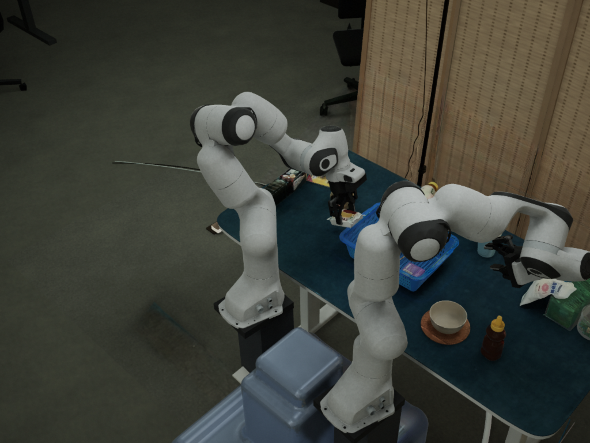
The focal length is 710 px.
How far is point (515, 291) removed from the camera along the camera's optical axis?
239.5cm

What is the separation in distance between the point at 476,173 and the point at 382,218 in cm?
182.2

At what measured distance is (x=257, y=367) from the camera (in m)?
2.183

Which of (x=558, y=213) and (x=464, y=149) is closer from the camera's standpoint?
(x=558, y=213)

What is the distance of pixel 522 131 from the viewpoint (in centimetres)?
305.8

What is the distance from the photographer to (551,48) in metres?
2.783

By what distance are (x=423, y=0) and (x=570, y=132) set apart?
854 mm

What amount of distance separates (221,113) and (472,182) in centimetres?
181.7

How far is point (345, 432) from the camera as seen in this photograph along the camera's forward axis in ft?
6.459

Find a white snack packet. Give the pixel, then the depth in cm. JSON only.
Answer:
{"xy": [351, 216], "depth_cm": 241.4}

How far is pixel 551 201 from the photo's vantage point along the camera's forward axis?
3091mm

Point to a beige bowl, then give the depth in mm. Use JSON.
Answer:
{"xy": [445, 314], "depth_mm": 2297}

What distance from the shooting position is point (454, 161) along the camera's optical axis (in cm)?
342.6

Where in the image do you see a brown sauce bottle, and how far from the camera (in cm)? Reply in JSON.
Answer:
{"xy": [492, 348], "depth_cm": 214.1}

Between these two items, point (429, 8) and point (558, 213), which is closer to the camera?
point (558, 213)

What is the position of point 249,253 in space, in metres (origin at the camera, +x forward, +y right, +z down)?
(2.067, -0.132, 0.093)

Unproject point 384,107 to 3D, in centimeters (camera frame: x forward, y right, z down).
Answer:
(359.4, 45.4, -57.6)

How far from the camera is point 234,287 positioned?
2288 mm

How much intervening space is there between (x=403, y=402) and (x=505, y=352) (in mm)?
385

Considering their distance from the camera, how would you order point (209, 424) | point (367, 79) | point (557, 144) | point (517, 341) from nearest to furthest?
point (517, 341)
point (209, 424)
point (557, 144)
point (367, 79)

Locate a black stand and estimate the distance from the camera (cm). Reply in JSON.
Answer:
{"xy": [443, 21], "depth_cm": 273.6}
